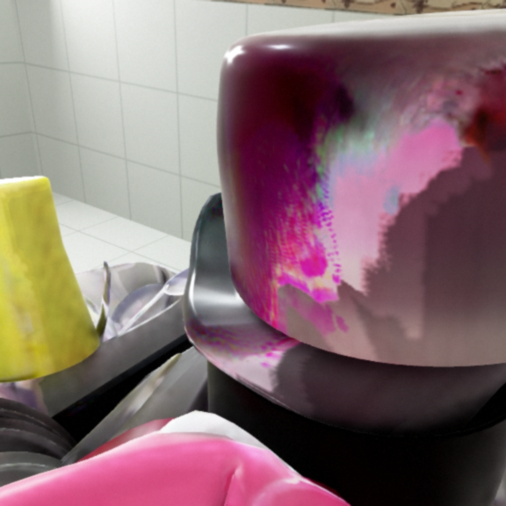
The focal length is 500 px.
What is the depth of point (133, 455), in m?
0.140
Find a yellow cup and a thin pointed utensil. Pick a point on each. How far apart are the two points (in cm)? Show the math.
Yellow cup: pixel (14, 256), depth ≈ 31.6 cm
Thin pointed utensil: pixel (106, 278), depth ≈ 31.1 cm
Gap in the image plane ≈ 6.2 cm
Depth gap = 31.6 - 31.1 = 0.5 cm
Straight-line distance = √(gap in the image plane² + depth gap²) = √(6.2² + 0.5²) = 6.2 cm
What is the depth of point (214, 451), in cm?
14.5
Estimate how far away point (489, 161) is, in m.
0.133
